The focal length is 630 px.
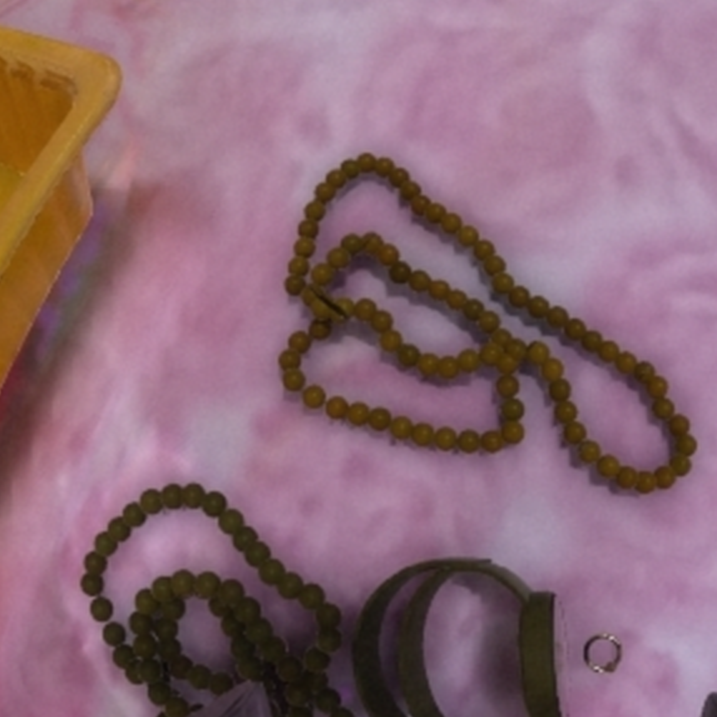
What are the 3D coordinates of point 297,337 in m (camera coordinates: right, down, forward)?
(-0.020, -0.007, 0.203)

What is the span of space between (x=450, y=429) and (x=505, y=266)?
5.7 cm

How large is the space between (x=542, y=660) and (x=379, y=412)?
8.7 centimetres

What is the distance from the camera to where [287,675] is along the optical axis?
17.3 cm

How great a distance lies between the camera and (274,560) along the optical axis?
185mm

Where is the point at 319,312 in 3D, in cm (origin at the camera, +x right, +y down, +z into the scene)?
(-1.2, -1.5, 19.8)

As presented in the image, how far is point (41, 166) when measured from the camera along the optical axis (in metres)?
0.16

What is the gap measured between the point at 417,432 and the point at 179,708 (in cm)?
11.5

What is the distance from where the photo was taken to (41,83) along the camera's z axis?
0.18m

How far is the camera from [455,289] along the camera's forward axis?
0.659 feet

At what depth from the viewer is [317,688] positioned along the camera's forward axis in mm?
173

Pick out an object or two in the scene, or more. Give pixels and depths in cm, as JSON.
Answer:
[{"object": "dark wristwatch", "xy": [550, 688], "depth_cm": 13.4}, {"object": "brown bead necklace", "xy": [324, 309], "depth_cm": 19.8}, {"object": "dark bead necklace", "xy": [239, 628], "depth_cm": 18.1}]

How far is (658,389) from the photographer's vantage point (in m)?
0.18

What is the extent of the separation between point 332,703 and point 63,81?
0.685 ft

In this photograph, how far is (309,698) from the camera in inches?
6.78
